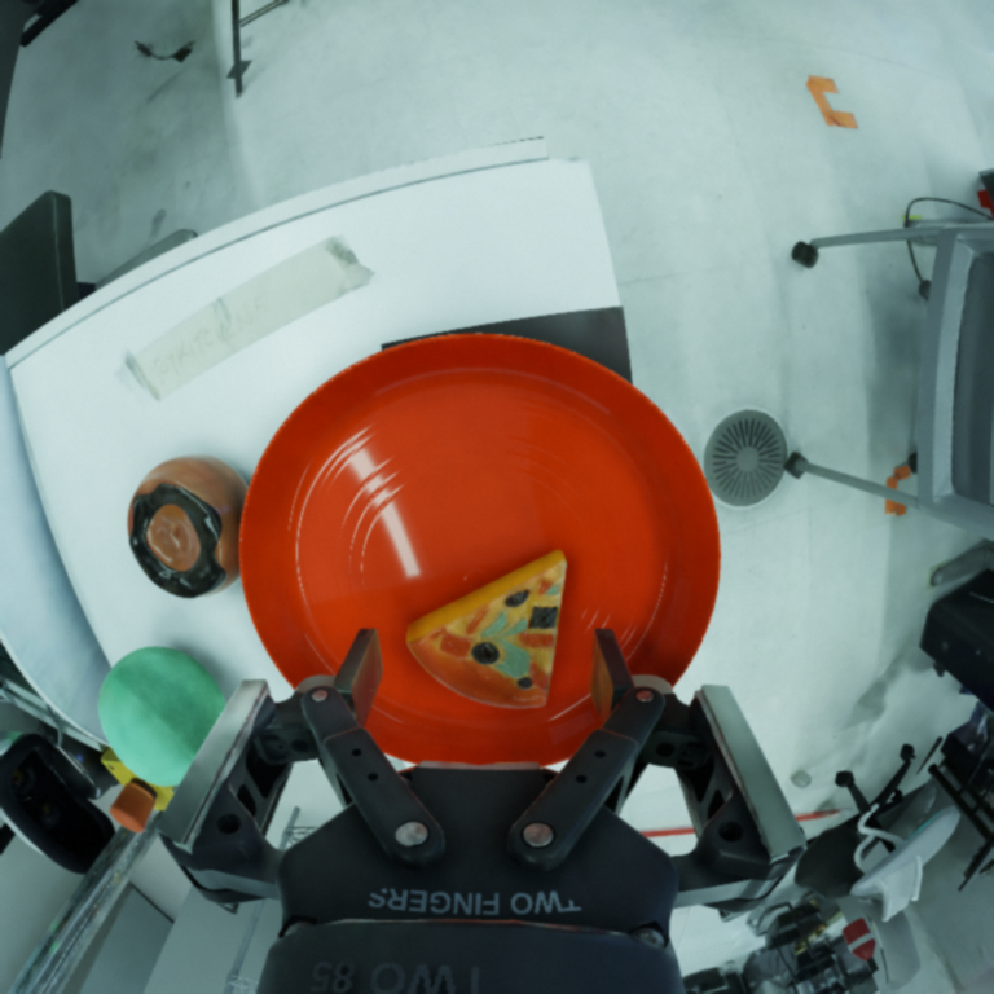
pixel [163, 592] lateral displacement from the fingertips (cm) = left 16
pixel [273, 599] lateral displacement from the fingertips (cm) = left 9
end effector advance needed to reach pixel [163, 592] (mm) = 16
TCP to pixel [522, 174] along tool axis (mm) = 18
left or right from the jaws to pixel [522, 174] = right
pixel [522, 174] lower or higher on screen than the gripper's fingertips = higher
